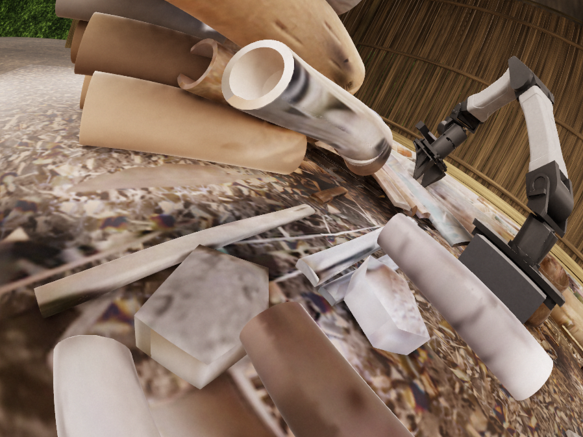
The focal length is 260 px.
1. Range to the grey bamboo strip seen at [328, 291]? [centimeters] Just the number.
21.6
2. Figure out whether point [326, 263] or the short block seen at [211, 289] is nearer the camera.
short block seen at [211, 289]
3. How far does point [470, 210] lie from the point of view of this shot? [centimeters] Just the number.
63.3
